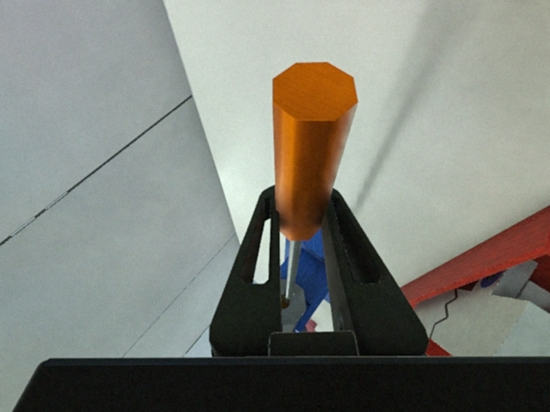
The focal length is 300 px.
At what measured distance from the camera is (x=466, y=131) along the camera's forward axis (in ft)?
0.495

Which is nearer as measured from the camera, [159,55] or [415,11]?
[415,11]

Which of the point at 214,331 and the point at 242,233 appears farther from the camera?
the point at 242,233

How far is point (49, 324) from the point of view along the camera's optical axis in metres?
0.349

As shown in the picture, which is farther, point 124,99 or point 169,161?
point 169,161

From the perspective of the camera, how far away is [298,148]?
7.1 cm

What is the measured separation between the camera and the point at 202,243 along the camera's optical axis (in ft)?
1.850

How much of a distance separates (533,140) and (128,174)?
32.8cm

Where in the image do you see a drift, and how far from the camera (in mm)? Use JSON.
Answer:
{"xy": [302, 102], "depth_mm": 65}

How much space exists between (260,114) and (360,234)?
0.622 ft

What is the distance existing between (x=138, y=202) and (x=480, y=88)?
340 millimetres

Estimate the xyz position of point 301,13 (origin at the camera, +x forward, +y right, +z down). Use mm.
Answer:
(163, 14, -106)

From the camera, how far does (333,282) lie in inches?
3.68

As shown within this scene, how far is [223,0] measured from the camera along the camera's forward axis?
0.192 metres

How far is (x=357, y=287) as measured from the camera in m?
0.080

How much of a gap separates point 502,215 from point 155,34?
28.9 cm

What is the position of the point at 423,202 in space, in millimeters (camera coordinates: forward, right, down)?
(209, 104, -2)

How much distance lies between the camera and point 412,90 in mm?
153
